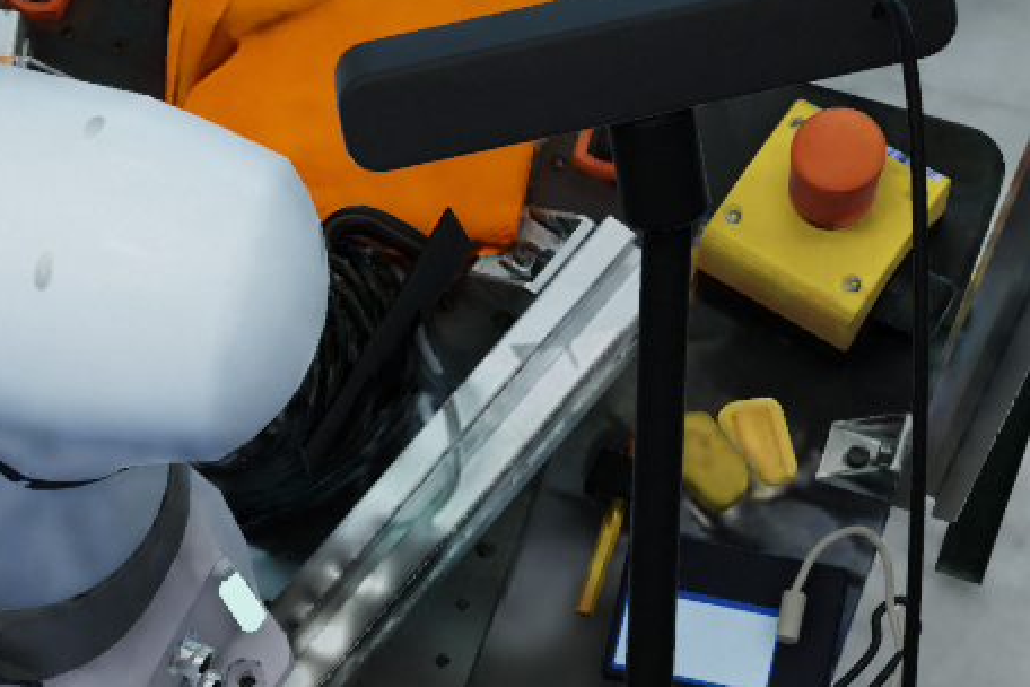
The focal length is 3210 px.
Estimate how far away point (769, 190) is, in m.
1.315
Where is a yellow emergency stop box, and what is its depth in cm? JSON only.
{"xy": [843, 209], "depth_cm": 128.0}
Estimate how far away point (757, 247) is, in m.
1.308
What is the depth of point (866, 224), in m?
1.304
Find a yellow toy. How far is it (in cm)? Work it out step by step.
Pixel: (769, 457)
Endpoints: (738, 401), (794, 474)
Size in the image = √((794 - 738)² + (474 - 401)²) = 92 px
Physical size ≈ 3.9 cm
Distance from the camera = focal length × physical size / size in the image = 3210 × 3.9 / 92 = 136.1 cm
